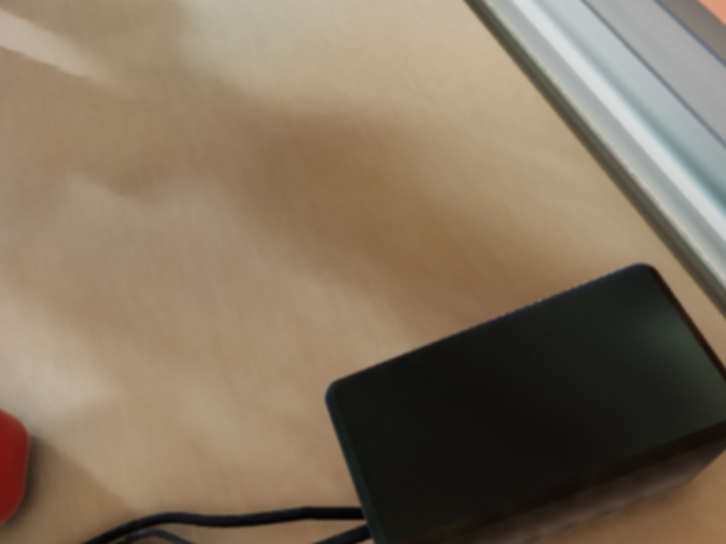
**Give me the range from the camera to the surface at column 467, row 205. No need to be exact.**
44 cm

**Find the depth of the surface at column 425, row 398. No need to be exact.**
28 cm

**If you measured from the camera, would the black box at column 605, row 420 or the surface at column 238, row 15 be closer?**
the black box at column 605, row 420

